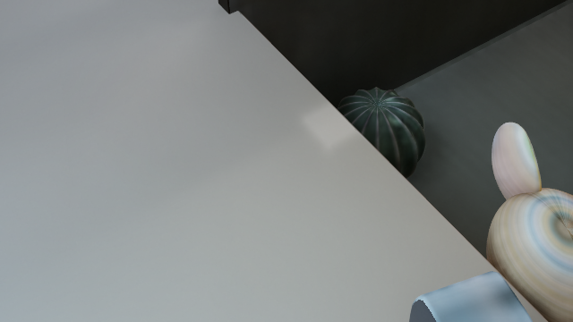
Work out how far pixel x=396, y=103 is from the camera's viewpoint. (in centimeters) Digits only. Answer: 81.9
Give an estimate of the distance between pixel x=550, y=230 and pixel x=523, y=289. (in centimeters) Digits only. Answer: 4.4
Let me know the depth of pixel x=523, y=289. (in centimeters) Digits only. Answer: 54.7
